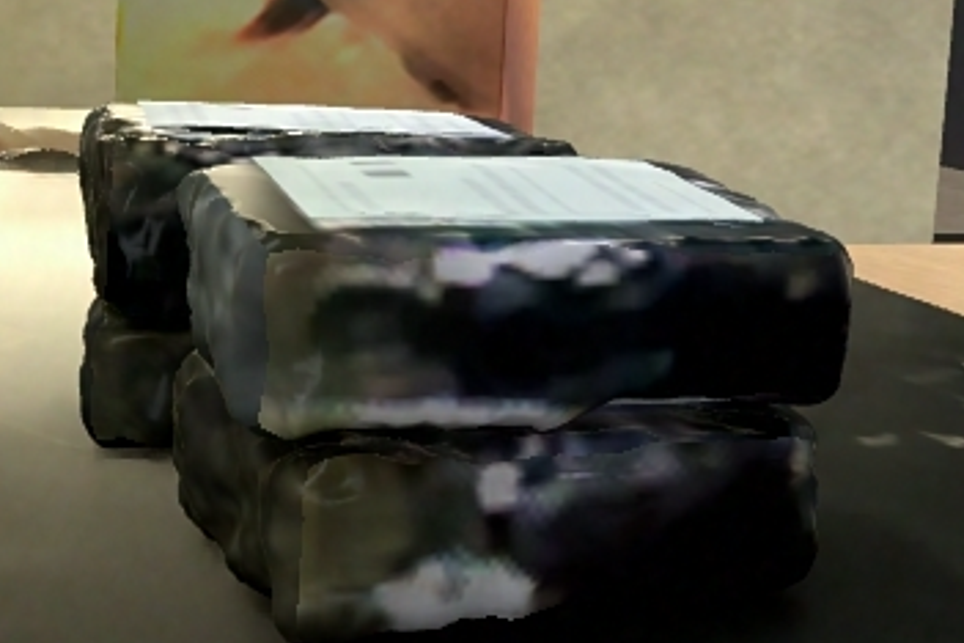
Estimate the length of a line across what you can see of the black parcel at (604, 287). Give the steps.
Actual span ~ 19.3 cm
Opposite edges: (187, 301), (854, 279)
Span in the image = sqrt((854 - 187)**2 + (301 - 279)**2) = 667 px
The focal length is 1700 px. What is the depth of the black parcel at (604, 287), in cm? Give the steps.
Distance = focal length * actual span / span in the image = 1700 * 19.3 / 667 = 49.2 cm
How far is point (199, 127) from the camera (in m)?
0.660
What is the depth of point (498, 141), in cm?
64.7
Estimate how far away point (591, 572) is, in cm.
49.4
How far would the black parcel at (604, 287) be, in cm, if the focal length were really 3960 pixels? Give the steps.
Distance = focal length * actual span / span in the image = 3960 * 19.3 / 667 = 114.6 cm
